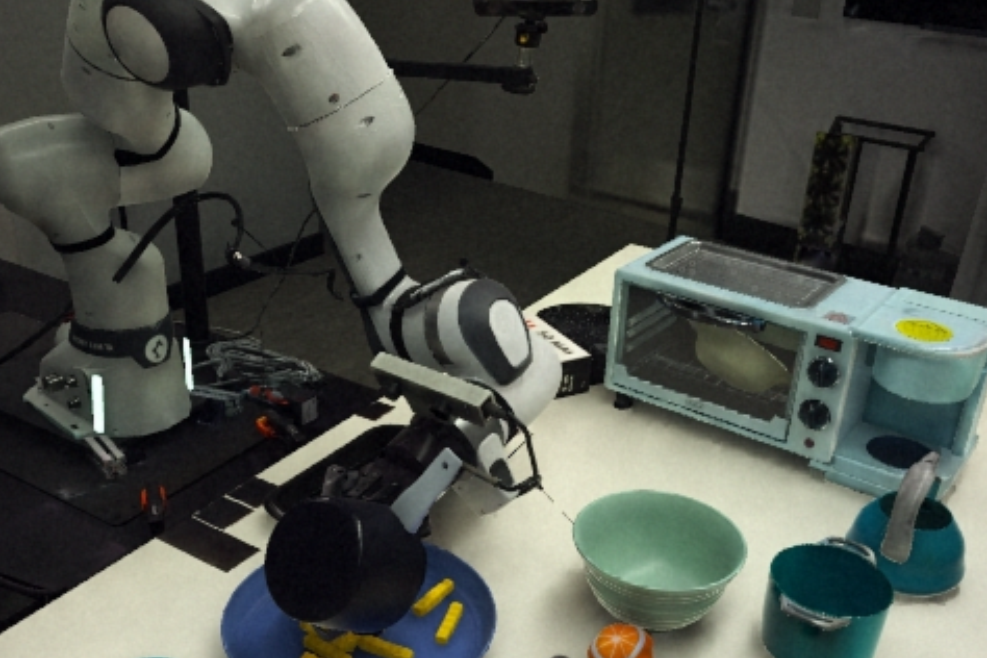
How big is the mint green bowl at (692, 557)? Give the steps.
True size ~ 16.0 cm
Edges: (601, 497), (712, 607)
Apparent size = sqrt((712 - 601)**2 + (607 - 497)**2) = 156 px
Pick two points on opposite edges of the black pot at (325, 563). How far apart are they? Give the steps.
True size ~ 11.1 cm
Edges: (355, 498), (398, 620)
Apparent size = sqrt((398 - 355)**2 + (620 - 498)**2) = 129 px
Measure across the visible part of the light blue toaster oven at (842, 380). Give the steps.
True size ~ 46.4 cm
Edges: (610, 322), (980, 415)
Apparent size = sqrt((980 - 610)**2 + (415 - 322)**2) = 382 px
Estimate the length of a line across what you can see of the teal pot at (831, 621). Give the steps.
True size ~ 10.8 cm
Edges: (764, 592), (884, 622)
Apparent size = sqrt((884 - 764)**2 + (622 - 592)**2) = 124 px
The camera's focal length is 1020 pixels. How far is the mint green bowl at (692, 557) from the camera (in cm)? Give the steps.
Depth = focal length * true size / apparent size = 1020 * 16.0 / 156 = 104.6 cm
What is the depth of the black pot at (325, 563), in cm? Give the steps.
Depth = focal length * true size / apparent size = 1020 * 11.1 / 129 = 87.8 cm
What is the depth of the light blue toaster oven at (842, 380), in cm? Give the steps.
Depth = focal length * true size / apparent size = 1020 * 46.4 / 382 = 123.9 cm
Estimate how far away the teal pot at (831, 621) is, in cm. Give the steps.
Depth = focal length * true size / apparent size = 1020 * 10.8 / 124 = 88.8 cm
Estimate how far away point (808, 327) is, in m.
1.19
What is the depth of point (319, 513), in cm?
83.4
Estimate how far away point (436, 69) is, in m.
1.42
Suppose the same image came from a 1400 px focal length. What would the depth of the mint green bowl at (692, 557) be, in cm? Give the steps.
Depth = focal length * true size / apparent size = 1400 * 16.0 / 156 = 143.6 cm
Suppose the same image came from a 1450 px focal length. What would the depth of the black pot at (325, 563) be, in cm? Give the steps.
Depth = focal length * true size / apparent size = 1450 * 11.1 / 129 = 124.8 cm
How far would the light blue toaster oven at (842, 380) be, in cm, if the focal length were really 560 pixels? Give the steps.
Depth = focal length * true size / apparent size = 560 * 46.4 / 382 = 68.0 cm
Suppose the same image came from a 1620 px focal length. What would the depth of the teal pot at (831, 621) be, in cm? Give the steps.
Depth = focal length * true size / apparent size = 1620 * 10.8 / 124 = 141.1 cm
